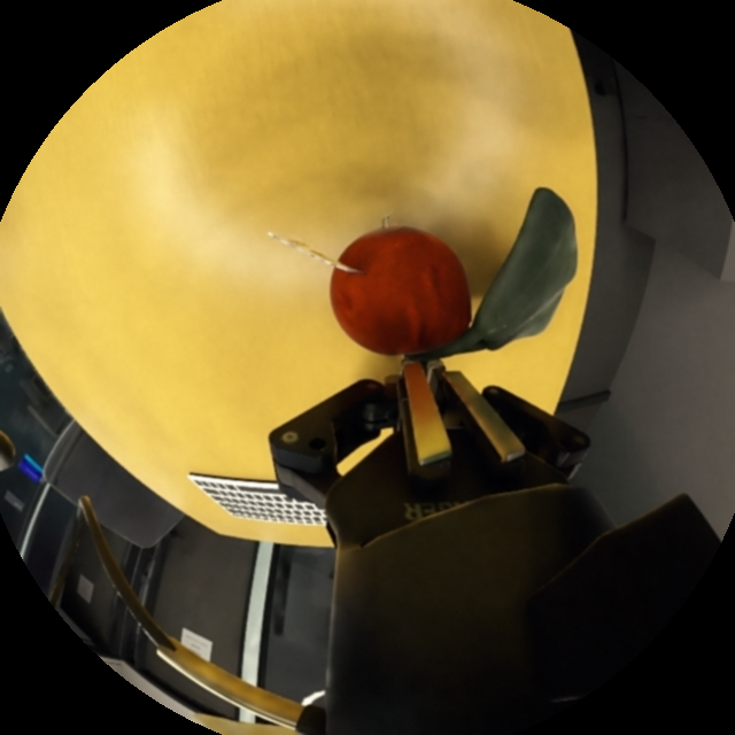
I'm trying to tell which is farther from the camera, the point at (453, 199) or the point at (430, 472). the point at (453, 199)
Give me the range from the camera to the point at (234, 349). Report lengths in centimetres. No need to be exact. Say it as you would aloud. twenty-three centimetres
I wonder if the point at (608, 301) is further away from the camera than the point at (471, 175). yes
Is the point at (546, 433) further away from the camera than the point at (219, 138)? no
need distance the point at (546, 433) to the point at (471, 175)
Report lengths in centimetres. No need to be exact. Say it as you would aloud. sixteen centimetres
